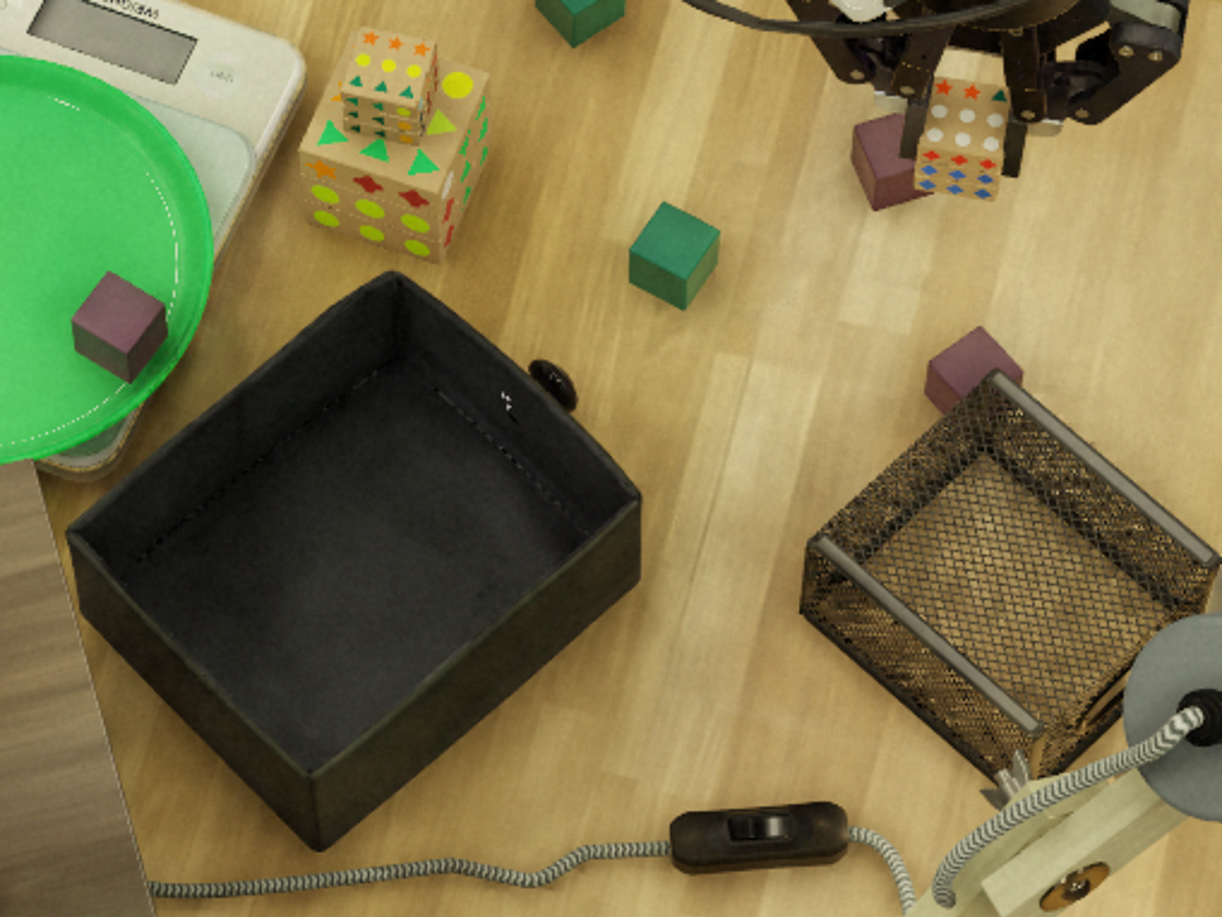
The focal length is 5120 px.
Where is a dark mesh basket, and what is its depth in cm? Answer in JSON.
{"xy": [1148, 510], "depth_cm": 181.7}
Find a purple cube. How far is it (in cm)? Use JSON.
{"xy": [109, 342], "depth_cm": 187.0}
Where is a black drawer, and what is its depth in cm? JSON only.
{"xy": [337, 594], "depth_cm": 187.2}
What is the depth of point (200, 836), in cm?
184.8
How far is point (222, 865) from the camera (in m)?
1.843
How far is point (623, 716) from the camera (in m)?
1.860
